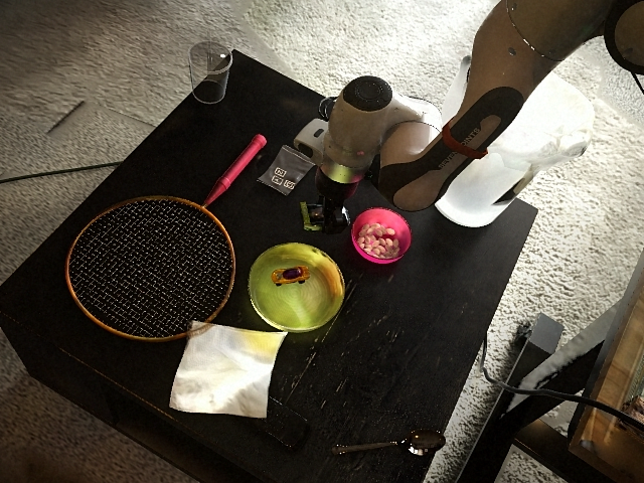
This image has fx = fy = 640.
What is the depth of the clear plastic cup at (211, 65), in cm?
132.7
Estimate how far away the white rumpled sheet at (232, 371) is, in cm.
109.9
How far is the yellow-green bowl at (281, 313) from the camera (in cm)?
121.2
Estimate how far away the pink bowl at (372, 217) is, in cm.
129.1
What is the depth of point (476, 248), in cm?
134.1
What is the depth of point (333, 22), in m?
2.250
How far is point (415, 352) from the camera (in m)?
1.191
